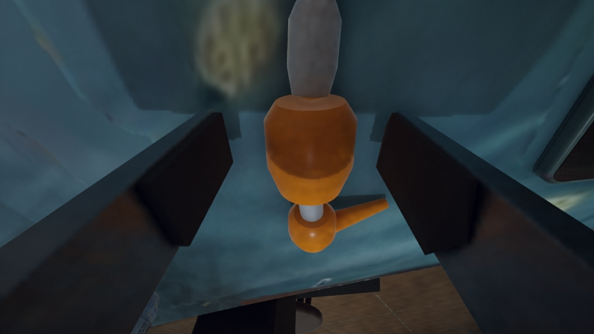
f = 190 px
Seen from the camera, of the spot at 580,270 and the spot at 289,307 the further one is the spot at 289,307.
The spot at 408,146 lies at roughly 5.8 centimeters from the camera.
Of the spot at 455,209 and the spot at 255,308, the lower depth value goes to the spot at 455,209.
